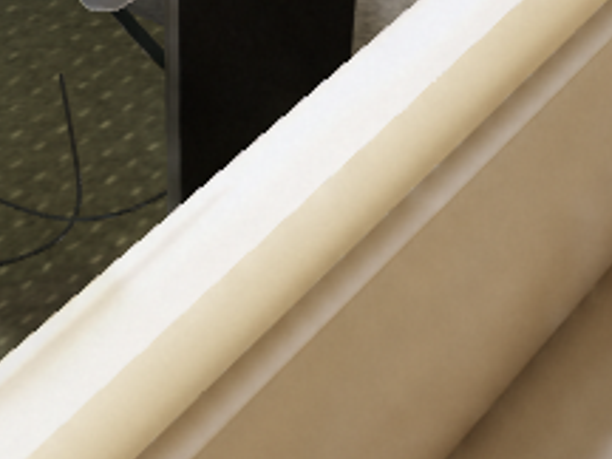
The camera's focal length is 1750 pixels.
| direct distance the surface at (364, 41)–the surface at (281, 126) | 1219 millimetres. |
| range to the surface at (281, 126) | 336 millimetres. |
| sensor-to-surface at (165, 296) distance | 298 millimetres. |
| the surface at (381, 120) to the surface at (454, 230) straight line | 36 millimetres. |
| camera range gap the surface at (364, 41) over the surface at (426, 341) | 1170 millimetres. |
| the surface at (454, 230) depth | 362 millimetres. |
| the surface at (381, 120) depth estimate | 338 millimetres. |
| point-to-point distance the surface at (426, 341)–the surface at (471, 7) | 71 millimetres. |
